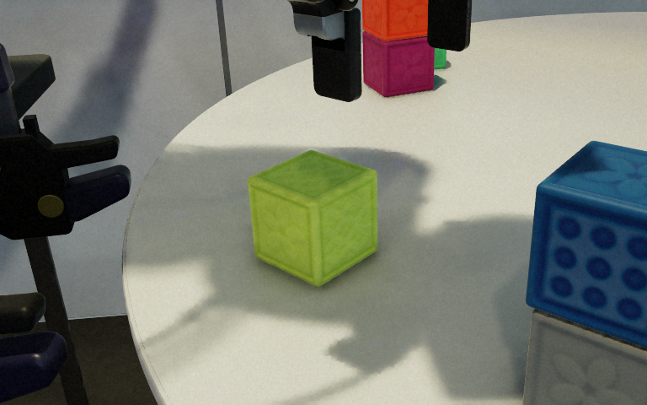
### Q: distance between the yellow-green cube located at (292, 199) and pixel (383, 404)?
12.3 cm

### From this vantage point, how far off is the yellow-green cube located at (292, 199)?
Approximately 38.8 cm.

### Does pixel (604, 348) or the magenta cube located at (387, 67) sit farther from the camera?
The magenta cube located at (387, 67) is deeper.

